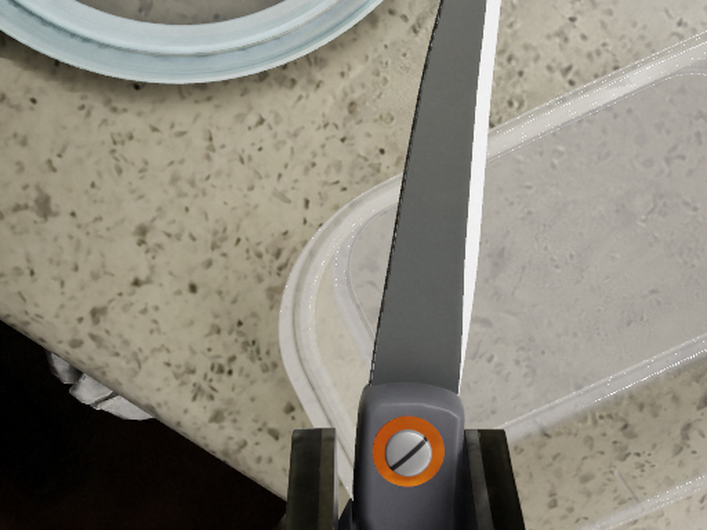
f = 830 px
* **camera depth of the spot at pixel <49, 475>:** 1.176 m
* **farther object (the spot at pixel <339, 29> | the spot at pixel <377, 478>):** the spot at pixel <339, 29>
* **the spot at pixel <53, 210>–the spot at pixel <339, 29> distance:** 0.115 m
* **the spot at pixel <438, 427> camera distance:** 0.134 m
* **distance from camera to the spot at pixel <53, 210>:** 0.284 m
